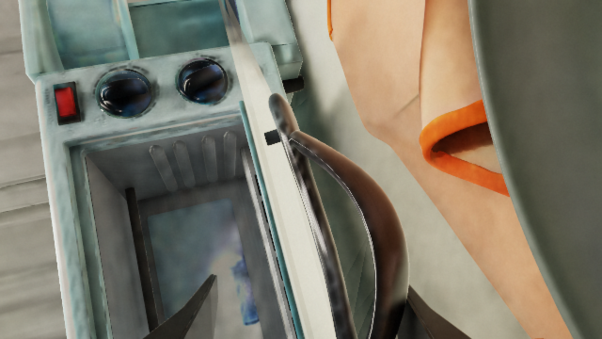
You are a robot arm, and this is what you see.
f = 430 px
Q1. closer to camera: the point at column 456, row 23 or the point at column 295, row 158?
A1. The point at column 456, row 23

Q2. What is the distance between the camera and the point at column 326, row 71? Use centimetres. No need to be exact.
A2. 32 cm

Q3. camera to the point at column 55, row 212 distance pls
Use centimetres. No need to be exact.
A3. 28 cm

